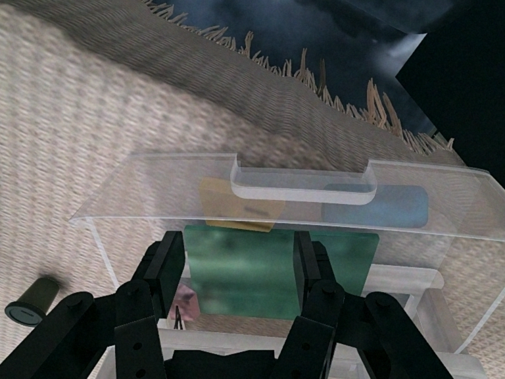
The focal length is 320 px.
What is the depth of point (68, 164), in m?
0.198
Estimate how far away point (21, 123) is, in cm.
18.4
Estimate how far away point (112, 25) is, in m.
0.192
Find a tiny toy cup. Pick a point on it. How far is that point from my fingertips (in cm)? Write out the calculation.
Where the fingertips would meet: pixel (238, 248), depth: about 16.2 cm
Tiny toy cup: pixel (33, 312), depth: about 24.4 cm
Ahead = object depth - fingertip depth = 24.4 - 16.2 = 8.2 cm
Right of the fingertips: about -16.2 cm
Down from the fingertips: about 6.4 cm
Straight-line distance = sqrt(ahead^2 + right^2 + down^2) = sqrt(8.2^2 + (-16.2)^2 + 6.4^2) = 19.3 cm
